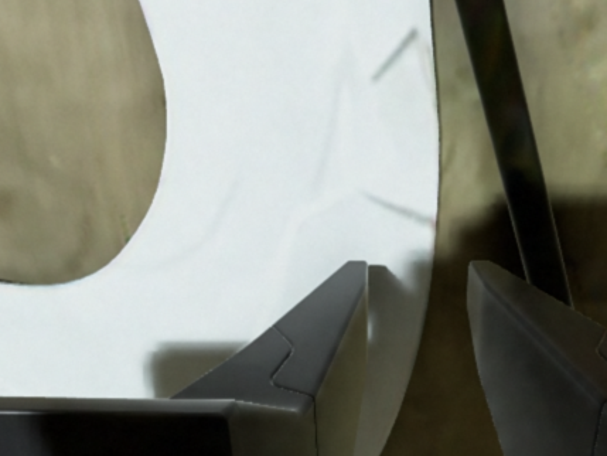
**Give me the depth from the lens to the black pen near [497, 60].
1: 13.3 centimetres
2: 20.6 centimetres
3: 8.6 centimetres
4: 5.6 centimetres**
3

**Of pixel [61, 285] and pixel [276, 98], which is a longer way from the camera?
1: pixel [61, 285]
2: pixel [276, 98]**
1

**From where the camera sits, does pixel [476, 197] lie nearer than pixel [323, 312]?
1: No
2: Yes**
1

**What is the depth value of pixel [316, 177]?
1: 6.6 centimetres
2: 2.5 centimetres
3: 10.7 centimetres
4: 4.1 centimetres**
3

